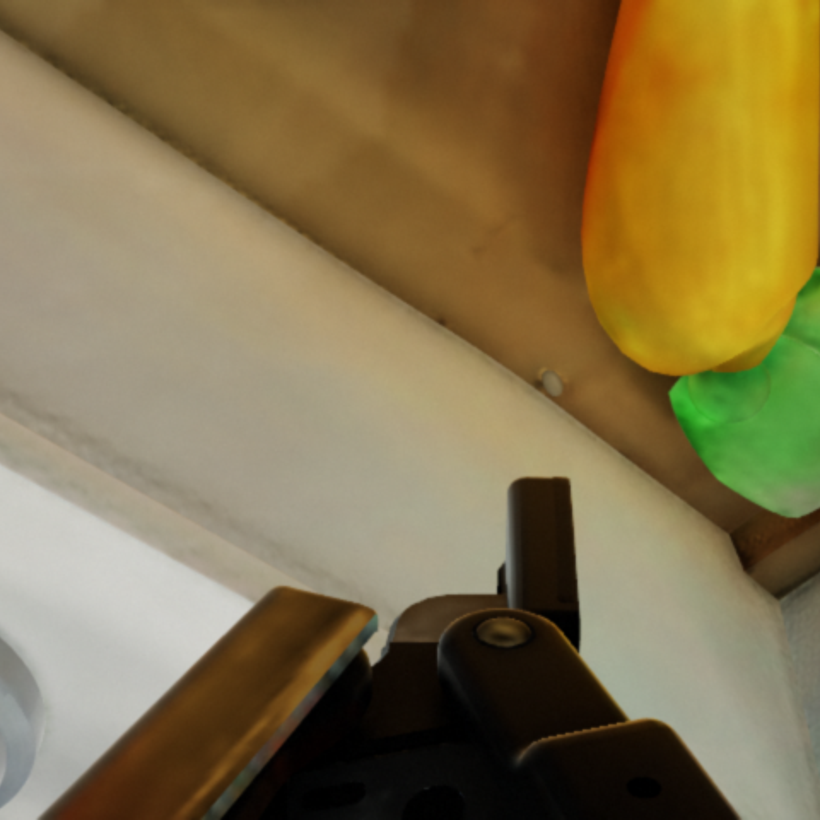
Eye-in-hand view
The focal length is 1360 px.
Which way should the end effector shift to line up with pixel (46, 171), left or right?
left
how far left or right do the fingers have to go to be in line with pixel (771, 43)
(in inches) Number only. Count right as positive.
+0.3
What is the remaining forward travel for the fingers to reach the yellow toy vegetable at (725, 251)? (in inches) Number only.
2.5
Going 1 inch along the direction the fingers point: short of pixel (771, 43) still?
yes
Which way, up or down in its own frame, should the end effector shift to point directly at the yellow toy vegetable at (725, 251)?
up
